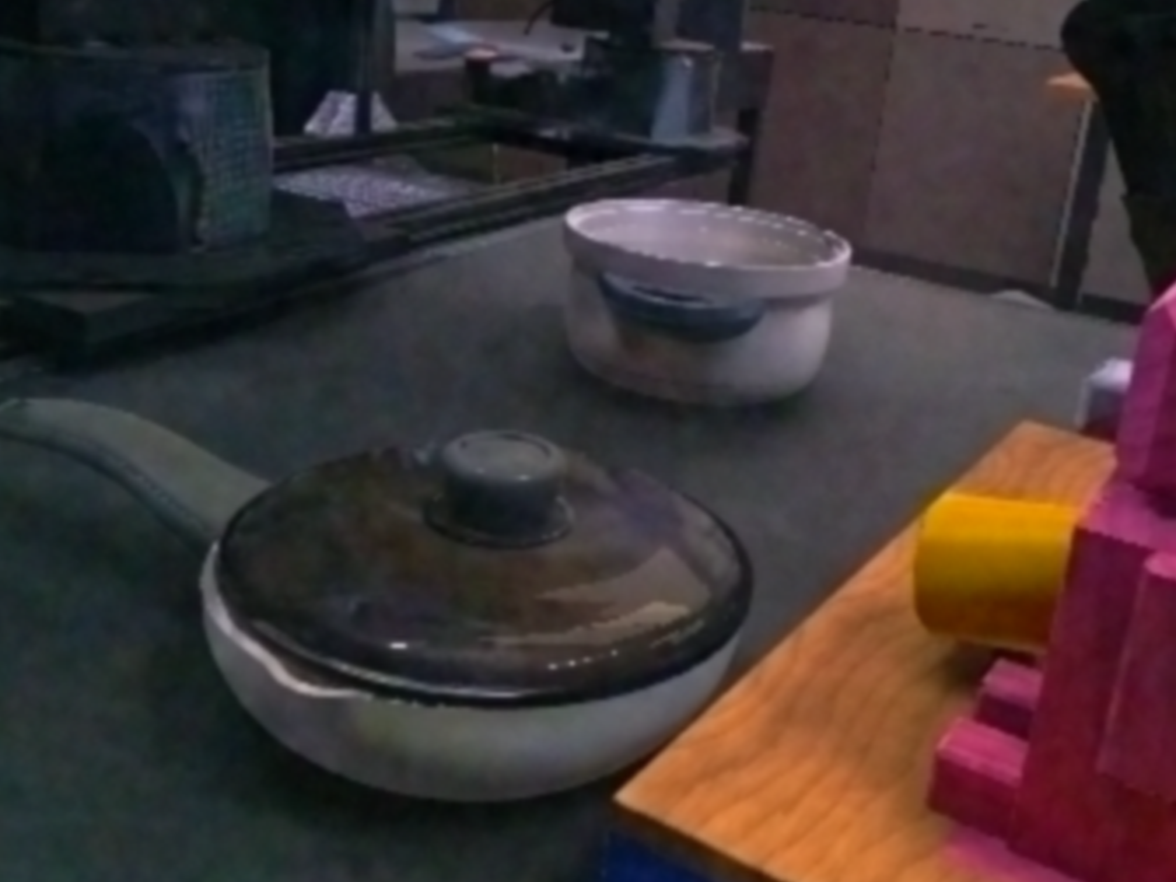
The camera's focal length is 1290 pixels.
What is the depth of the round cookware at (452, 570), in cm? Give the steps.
Real span ≈ 11.2 cm
Opposite edges: (213, 570), (751, 570)
Span in pixels = 751 - 213 = 538 px
Depth = focal length * real span / span in pixels = 1290 * 11.2 / 538 = 26.9 cm
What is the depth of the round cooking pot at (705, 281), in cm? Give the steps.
Real span ≈ 10.4 cm
Opposite edges: (567, 288), (832, 317)
Span in pixels = sqrt((832 - 567)^2 + (317 - 288)^2) = 267 px
Depth = focal length * real span / span in pixels = 1290 * 10.4 / 267 = 50.2 cm
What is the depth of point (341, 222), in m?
0.58
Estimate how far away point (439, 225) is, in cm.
69.5
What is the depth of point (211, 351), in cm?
49.0
